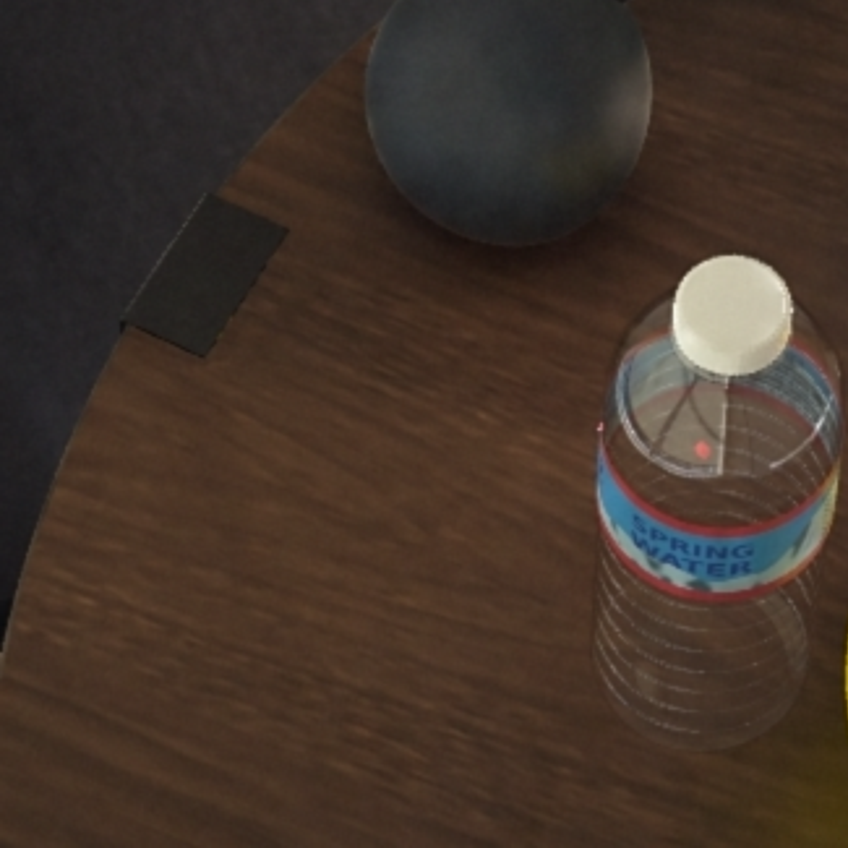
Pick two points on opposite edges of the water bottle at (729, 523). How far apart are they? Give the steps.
True size ≈ 6.0 cm
Edges: (597, 511), (829, 532)
Size in pixels = √((829 − 597)² + (532 − 511)²) = 233 px
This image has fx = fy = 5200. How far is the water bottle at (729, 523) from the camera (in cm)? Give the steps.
Distance = focal length × true size / size in pixels = 5200 × 6.0 / 233 = 133.9 cm
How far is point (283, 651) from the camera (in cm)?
144.4
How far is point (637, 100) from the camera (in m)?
1.492
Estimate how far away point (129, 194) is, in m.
2.277
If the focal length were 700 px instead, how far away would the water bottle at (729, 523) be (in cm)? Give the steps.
Distance = focal length × true size / size in pixels = 700 × 6.0 / 233 = 18.0 cm
